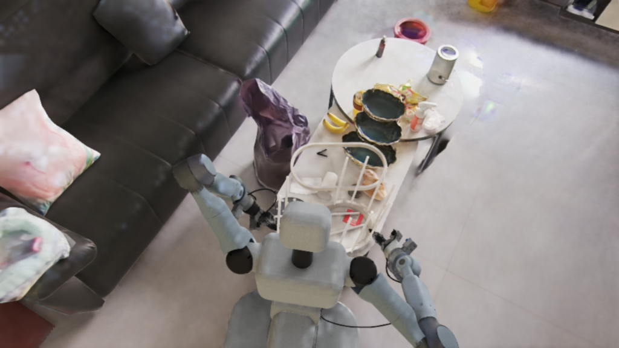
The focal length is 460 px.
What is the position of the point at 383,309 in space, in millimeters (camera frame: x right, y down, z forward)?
(247, 452, 1526)

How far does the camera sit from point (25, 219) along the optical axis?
1848 mm

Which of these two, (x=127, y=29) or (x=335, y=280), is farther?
(x=127, y=29)

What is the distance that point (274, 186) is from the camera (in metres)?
2.530

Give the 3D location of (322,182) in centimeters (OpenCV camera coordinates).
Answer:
(6.0, 4.0, 210.3)

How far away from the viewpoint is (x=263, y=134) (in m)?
2.357

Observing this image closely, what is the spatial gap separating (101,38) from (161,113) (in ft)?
1.579

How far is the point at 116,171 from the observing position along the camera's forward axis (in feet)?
7.133

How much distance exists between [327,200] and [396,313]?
725mm

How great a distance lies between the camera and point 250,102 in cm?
232.2

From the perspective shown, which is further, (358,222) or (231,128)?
(231,128)

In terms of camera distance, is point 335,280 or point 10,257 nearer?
point 335,280

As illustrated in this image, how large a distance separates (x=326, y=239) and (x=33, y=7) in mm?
1714

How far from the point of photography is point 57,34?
213.3cm

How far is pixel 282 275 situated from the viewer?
59.88 inches

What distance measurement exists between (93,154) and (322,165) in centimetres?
108.2

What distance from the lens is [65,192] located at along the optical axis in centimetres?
210.6

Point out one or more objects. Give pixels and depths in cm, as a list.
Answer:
- dish (376,102): 199.7 cm
- flowered pillow (42,168): 197.4 cm
- black cushion (126,19): 234.2 cm
